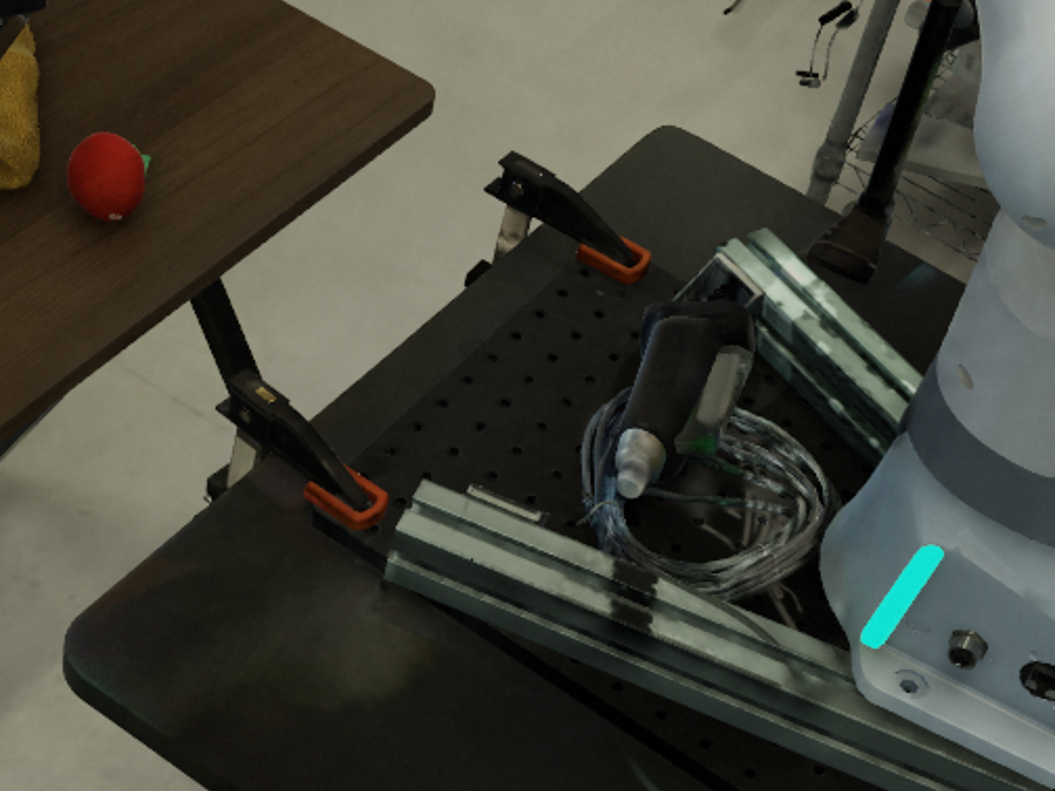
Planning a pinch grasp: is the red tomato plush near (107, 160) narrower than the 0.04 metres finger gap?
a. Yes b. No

b

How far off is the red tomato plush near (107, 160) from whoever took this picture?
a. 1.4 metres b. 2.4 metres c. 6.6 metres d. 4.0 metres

a

